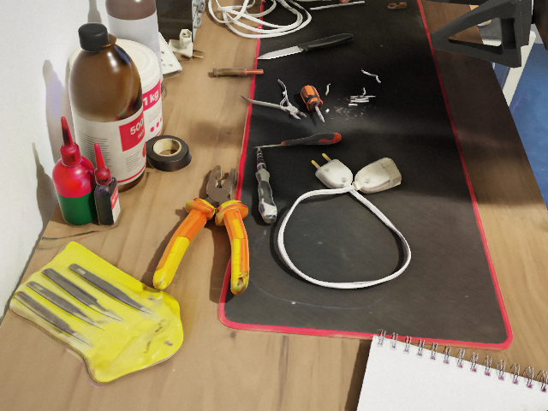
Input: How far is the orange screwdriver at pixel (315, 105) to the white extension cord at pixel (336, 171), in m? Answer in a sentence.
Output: It's about 0.149 m.
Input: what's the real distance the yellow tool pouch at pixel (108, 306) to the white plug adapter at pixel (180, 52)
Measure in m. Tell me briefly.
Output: Roughly 0.493 m in a straight line.
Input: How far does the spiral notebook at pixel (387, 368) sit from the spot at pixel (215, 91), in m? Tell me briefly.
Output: ~0.520 m
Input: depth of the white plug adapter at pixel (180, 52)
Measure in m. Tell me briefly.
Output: Maybe 0.993 m.
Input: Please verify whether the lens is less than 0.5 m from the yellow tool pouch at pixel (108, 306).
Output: no
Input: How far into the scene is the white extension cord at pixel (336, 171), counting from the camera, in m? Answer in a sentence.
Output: Its depth is about 0.797 m.
